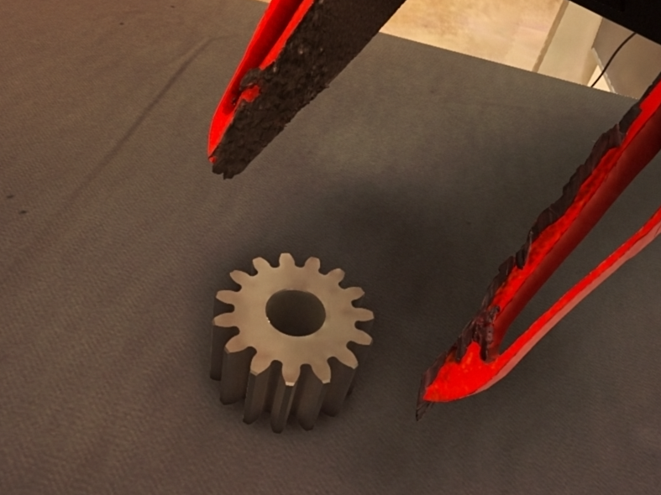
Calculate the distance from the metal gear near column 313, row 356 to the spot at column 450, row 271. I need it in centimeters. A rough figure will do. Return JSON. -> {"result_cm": 8}
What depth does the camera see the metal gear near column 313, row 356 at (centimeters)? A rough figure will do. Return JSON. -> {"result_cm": 13}
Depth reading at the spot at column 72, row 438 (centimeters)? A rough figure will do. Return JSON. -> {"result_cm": 13}
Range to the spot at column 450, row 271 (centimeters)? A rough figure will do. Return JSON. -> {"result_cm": 20}
